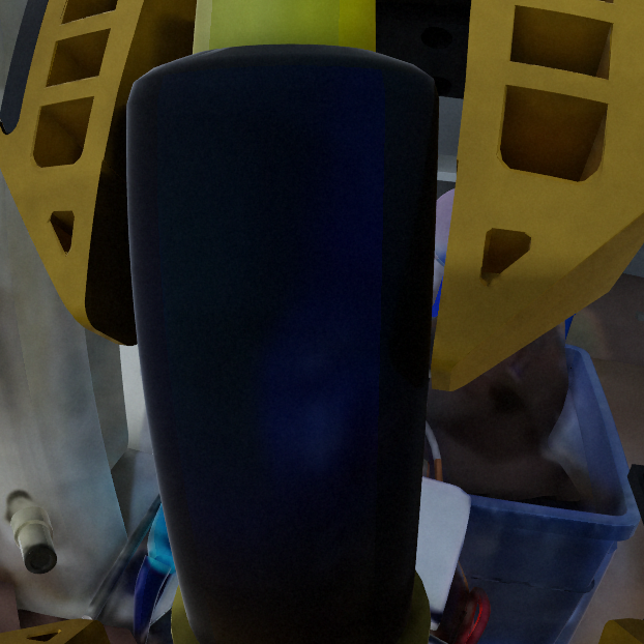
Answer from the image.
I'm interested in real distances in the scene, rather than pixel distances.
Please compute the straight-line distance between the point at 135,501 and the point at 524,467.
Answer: Just about 56.4 cm.
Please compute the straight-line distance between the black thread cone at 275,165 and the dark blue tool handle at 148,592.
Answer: Just about 24.7 cm.
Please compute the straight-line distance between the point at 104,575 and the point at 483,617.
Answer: Just about 21.6 cm.
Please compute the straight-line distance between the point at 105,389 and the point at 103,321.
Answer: Just about 24.8 cm.
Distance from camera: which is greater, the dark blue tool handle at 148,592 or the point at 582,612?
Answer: It's the point at 582,612.
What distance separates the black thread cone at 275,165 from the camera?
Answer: 4.8 cm or so.
